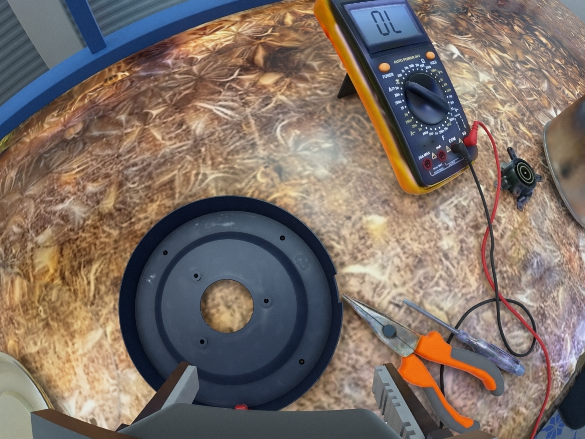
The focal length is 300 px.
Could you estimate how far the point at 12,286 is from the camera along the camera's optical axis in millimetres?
193

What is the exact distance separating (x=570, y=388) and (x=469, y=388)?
0.478 ft

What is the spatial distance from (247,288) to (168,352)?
0.076 m

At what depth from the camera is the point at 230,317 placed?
0.655 feet

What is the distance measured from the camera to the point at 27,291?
0.634 ft

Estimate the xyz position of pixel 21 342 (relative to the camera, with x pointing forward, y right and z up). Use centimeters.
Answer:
(17.5, -24.7, -11.2)

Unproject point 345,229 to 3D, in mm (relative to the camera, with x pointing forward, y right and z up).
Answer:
(227, 41, -8)

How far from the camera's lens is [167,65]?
0.966ft

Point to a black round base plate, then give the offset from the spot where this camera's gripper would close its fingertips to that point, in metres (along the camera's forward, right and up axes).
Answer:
[223, 234], offset (0.116, -0.049, 0.051)

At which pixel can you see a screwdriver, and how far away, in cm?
[514,368], 17.4 cm

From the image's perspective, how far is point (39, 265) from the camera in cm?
20.3

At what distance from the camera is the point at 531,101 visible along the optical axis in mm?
308

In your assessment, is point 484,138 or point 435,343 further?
point 484,138

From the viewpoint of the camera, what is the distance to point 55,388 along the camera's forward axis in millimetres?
165

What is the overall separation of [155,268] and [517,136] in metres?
0.405

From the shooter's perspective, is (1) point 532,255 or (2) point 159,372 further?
(1) point 532,255

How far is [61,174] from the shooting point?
0.238 metres

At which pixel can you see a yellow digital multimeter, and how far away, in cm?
[386,70], 19.5 cm

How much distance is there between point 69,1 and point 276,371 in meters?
0.418

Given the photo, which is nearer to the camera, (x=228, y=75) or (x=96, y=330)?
(x=96, y=330)

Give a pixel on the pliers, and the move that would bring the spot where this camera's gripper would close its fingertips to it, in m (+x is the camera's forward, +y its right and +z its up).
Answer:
(426, 350), offset (0.078, 0.096, -0.029)
